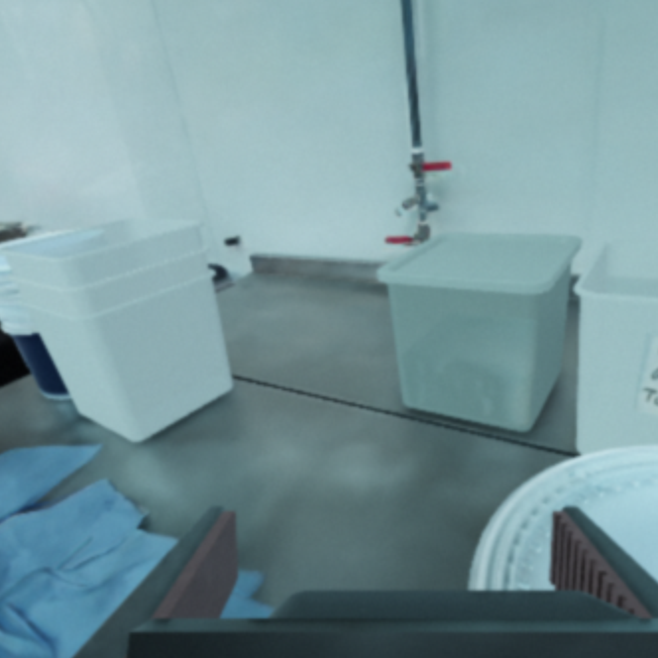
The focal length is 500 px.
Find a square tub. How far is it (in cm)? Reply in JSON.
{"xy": [480, 343], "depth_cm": 68.1}
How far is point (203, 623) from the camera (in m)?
0.02
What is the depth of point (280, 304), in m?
1.35
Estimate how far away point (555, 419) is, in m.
0.74
